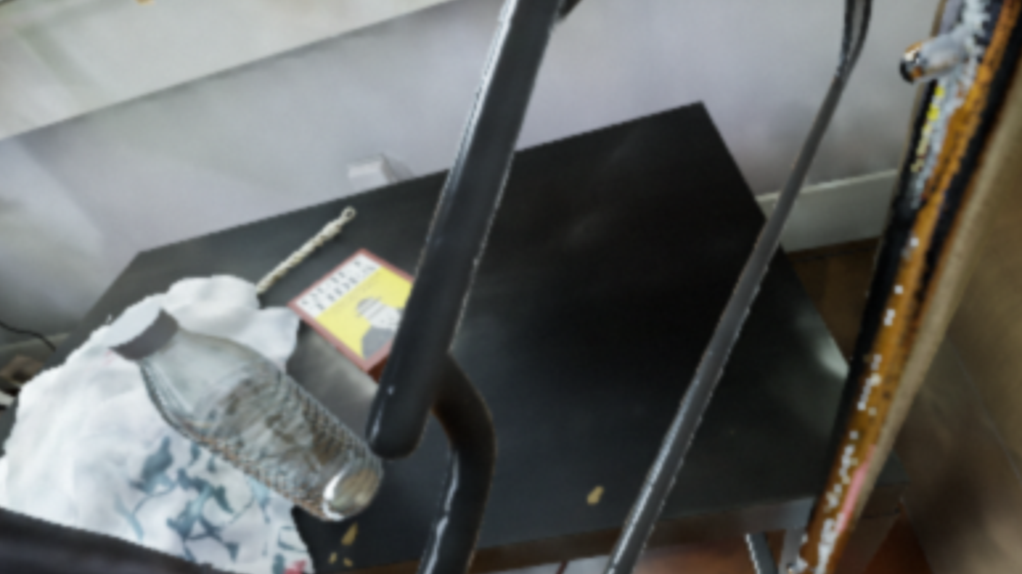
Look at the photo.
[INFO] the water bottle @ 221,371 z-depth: 0.27 metres
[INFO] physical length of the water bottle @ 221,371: 0.18 metres
